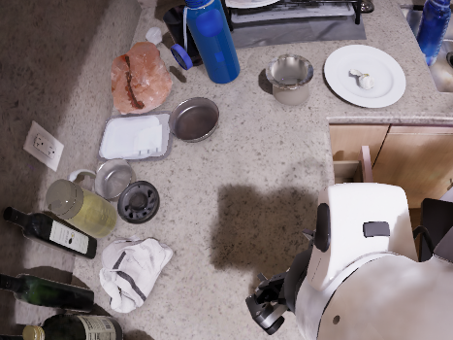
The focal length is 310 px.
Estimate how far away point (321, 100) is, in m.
0.706
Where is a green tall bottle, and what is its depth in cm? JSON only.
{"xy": [61, 299], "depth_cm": 58.5}
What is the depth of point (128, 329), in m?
0.640
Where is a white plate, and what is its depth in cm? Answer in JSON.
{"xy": [382, 93], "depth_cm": 65.1}
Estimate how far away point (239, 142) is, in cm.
73.4
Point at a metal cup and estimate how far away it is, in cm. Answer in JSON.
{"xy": [287, 74], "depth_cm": 74.7}
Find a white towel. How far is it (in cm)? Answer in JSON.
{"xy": [130, 291], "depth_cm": 61.3}
